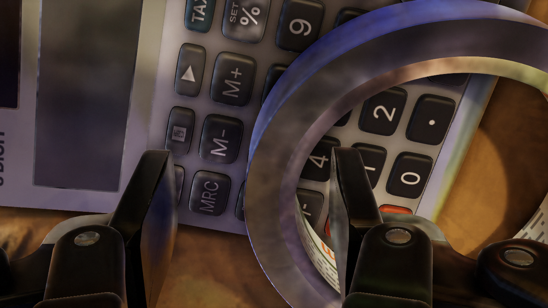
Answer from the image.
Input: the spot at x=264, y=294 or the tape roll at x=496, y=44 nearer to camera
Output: The tape roll at x=496, y=44
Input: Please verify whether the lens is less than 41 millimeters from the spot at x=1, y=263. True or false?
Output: False
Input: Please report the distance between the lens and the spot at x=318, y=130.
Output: 13 centimeters
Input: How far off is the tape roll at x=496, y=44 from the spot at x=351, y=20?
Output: 4 centimeters
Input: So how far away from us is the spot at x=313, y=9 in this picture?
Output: 14 centimeters
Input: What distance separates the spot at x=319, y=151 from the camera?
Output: 16 centimeters
